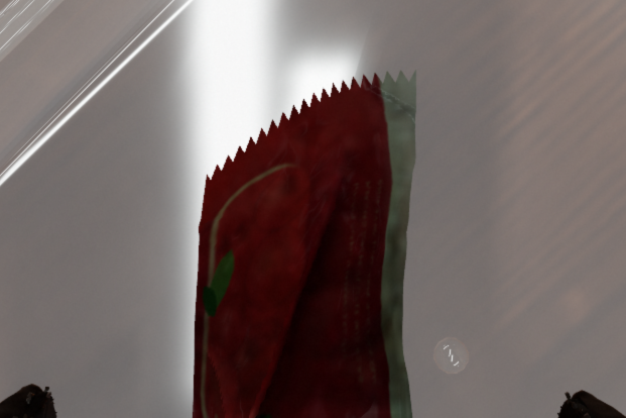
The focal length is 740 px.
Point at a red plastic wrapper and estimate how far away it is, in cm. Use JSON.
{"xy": [289, 334], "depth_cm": 11.0}
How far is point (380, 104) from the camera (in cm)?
10.5
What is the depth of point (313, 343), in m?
0.109
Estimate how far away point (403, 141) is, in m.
0.106
